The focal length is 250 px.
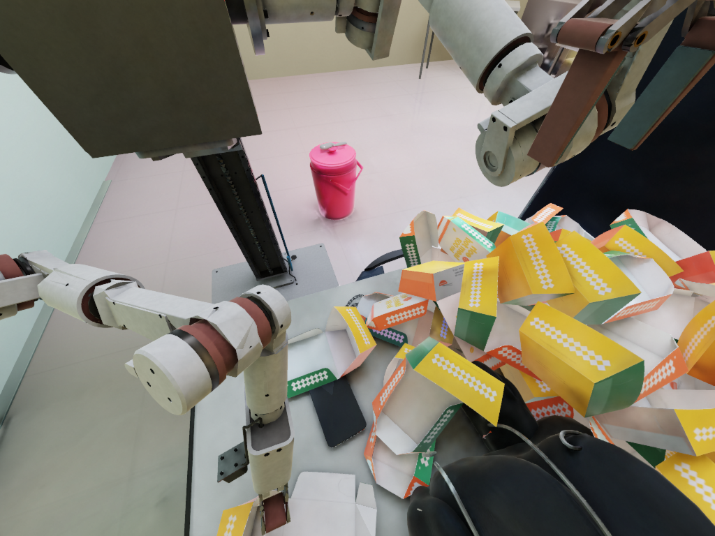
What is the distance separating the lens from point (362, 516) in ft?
1.158

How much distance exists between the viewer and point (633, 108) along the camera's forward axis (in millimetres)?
189

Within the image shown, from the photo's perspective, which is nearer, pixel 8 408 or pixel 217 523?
pixel 217 523

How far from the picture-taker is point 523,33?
0.259 meters

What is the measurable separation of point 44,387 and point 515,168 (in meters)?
2.113

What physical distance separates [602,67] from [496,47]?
0.605 ft

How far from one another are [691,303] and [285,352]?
61.7cm

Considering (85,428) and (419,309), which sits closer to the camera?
(419,309)

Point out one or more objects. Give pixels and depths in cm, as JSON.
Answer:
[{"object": "takeaway box", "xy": [399, 423], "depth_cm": 41.3}]

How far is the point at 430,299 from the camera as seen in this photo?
440mm

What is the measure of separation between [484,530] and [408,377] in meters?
0.204

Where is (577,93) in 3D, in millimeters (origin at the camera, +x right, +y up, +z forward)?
(131, 104, 148)

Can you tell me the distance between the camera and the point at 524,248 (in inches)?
13.78

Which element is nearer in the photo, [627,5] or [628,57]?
[627,5]

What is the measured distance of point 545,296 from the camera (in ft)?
1.148

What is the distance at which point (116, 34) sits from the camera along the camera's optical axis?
1.028ft

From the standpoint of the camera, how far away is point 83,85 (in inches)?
13.25

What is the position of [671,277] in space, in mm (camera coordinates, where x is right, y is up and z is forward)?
(540, -16, 428)
